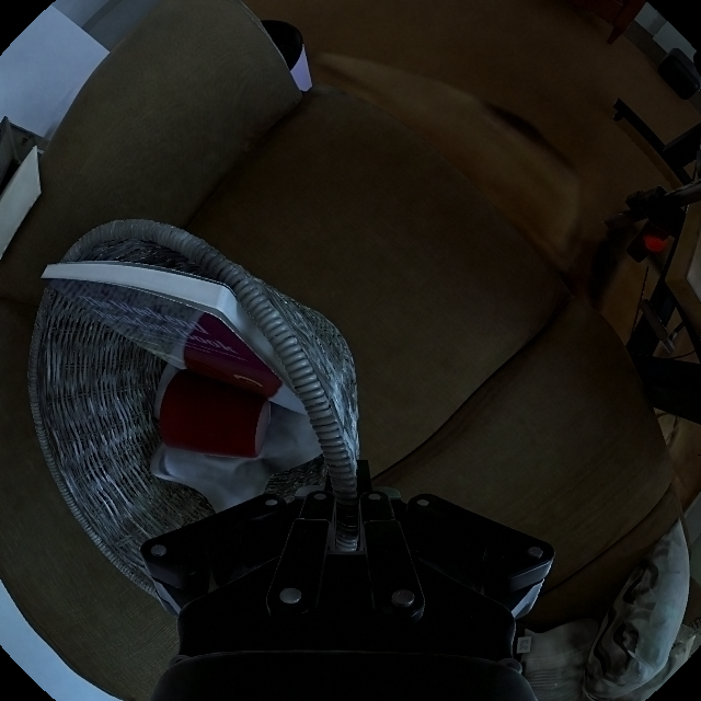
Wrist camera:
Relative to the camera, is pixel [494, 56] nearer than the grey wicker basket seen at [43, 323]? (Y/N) N
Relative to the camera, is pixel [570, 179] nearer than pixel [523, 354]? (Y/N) N
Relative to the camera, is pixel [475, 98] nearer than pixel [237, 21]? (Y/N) N
